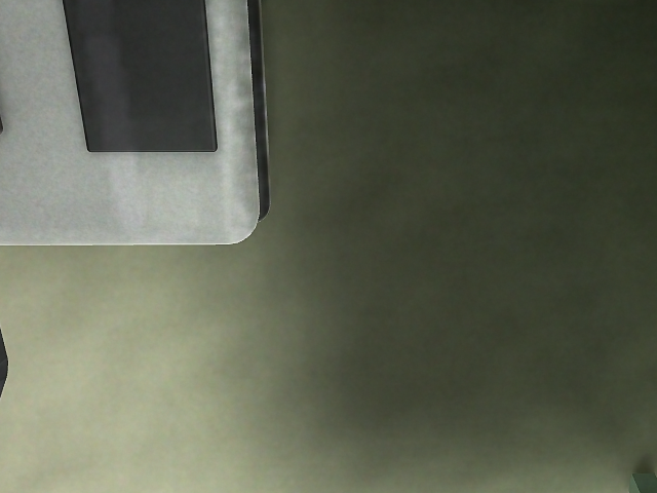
Of pixel [171, 4] and pixel [36, 230], which is a longer way from the camera?
A) pixel [36, 230] B) pixel [171, 4]
A
Are the camera and pixel [129, 11] separated by more than 2 m?
A) Yes B) No
B
Measure pixel [128, 133] to pixel [36, 230], straight line.
A) 0.112 m B) 0.069 m C) 0.183 m
C
What's the distance from my viewpoint to pixel [207, 145]?
A) 0.920 m B) 0.568 m
A
